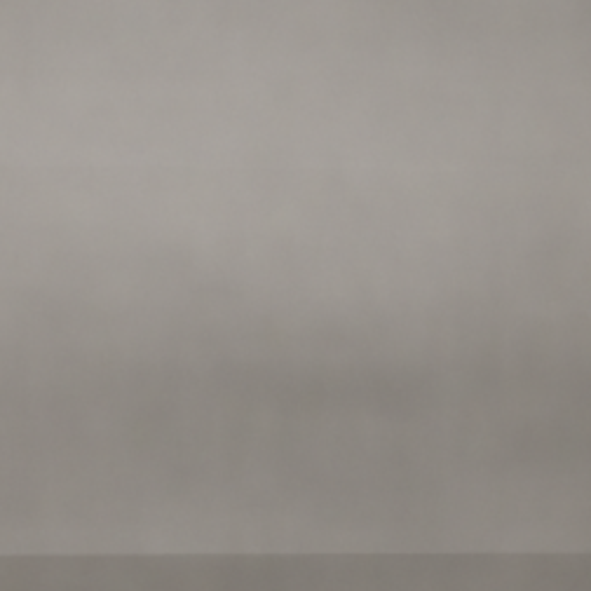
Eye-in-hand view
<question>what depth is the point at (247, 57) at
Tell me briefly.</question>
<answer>Depth: 6.2 inches.</answer>
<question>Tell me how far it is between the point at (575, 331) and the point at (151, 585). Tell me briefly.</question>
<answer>Roughly 2.3 inches.</answer>
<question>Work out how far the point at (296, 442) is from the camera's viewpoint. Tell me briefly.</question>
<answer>That's 6.1 inches.</answer>
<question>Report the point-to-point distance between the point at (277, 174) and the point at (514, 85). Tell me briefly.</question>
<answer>~1.2 inches</answer>
